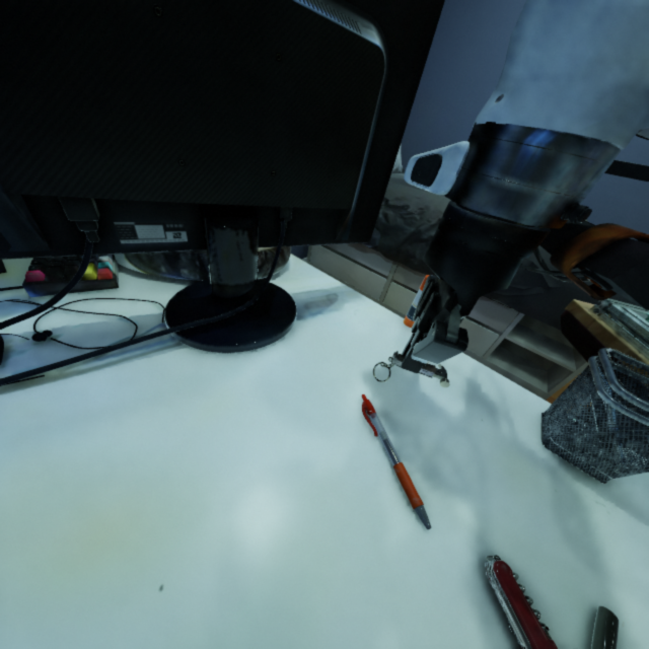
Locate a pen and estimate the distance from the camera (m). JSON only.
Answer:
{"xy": [387, 445], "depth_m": 0.266}

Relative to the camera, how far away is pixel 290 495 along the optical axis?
223mm

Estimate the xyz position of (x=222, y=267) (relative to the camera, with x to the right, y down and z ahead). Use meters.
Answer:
(-0.140, -0.079, 0.330)

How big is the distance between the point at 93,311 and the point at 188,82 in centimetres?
32.6

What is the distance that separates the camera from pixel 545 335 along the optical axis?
154.1cm

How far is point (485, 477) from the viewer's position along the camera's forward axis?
0.270 m

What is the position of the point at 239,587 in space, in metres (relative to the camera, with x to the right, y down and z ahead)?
(-0.061, 0.190, 0.174)

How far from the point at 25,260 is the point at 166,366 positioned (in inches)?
14.92

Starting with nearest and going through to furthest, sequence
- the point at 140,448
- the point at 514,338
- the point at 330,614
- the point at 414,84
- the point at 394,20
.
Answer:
1. the point at 330,614
2. the point at 140,448
3. the point at 394,20
4. the point at 414,84
5. the point at 514,338

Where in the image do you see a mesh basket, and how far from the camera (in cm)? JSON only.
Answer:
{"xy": [634, 362], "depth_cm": 28.6}

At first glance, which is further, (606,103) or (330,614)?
(330,614)

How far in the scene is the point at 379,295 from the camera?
1898 millimetres

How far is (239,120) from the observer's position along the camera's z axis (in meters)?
0.250

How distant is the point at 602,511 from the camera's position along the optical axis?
26.4 centimetres

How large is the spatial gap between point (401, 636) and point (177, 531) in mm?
181

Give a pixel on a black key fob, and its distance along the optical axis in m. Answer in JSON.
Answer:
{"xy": [605, 626], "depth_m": 0.186}

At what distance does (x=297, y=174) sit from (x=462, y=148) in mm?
208

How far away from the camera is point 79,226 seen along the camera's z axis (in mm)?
249

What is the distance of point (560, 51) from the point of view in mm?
123

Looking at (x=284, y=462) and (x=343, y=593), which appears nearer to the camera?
(x=343, y=593)
